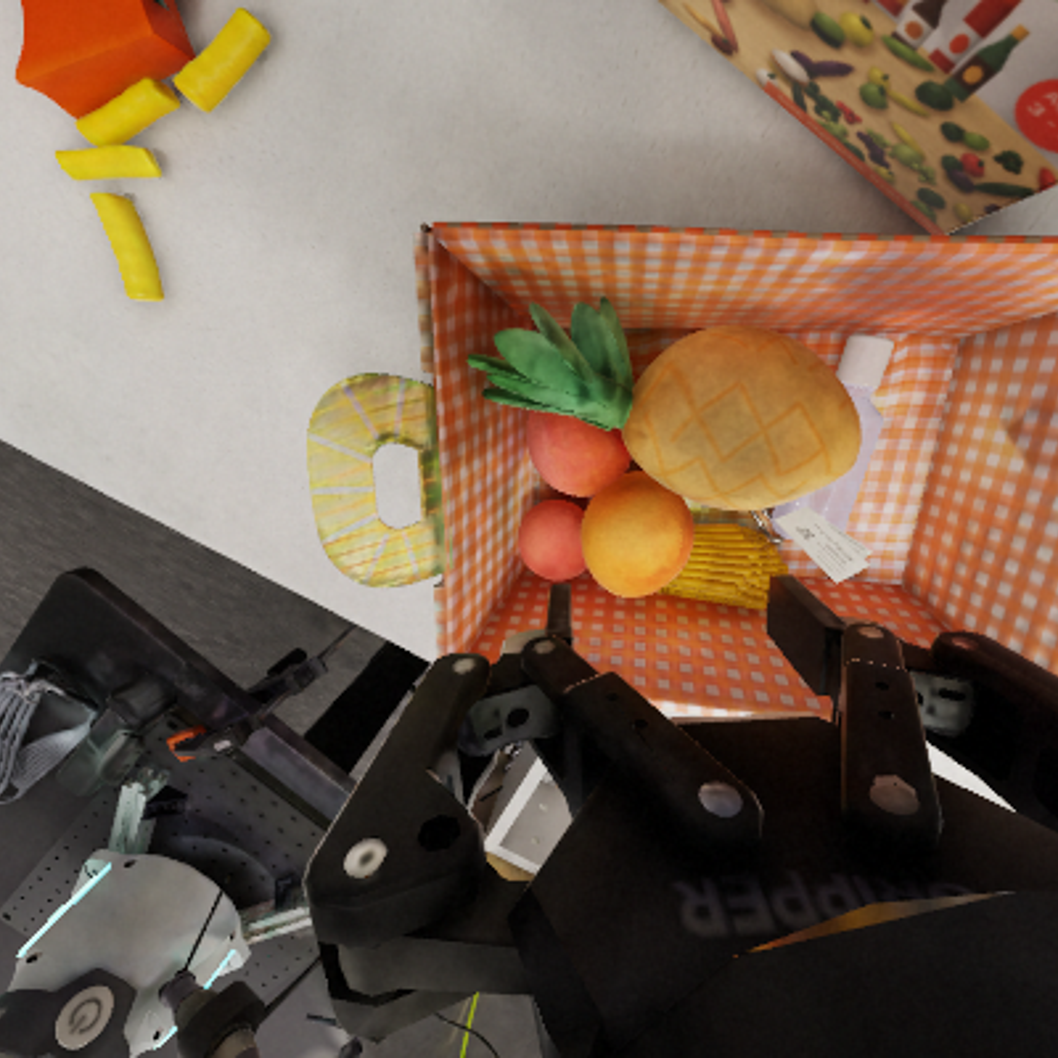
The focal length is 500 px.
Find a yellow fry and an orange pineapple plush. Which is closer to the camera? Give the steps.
Yellow fry: at (220, 70), depth: about 23.7 cm
Orange pineapple plush: at (744, 392), depth: about 18.6 cm
Compare the depths: 18.6 < 23.7
Answer: orange pineapple plush
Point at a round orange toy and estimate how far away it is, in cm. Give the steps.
Position in the image: (630, 509)
Opposite edges: (587, 568), (686, 502)
Apparent span = sqrt((686 - 587)^2 + (568 - 502)^2) = 119 px
Real span: about 5.5 cm
Distance from the camera = focal length * real span / apparent span = 500 * 5.5 / 119 = 23.1 cm
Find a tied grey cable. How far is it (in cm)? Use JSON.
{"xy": [22, 763], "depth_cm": 54.1}
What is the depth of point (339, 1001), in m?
0.069
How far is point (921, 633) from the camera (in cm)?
25.0
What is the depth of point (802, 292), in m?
0.194
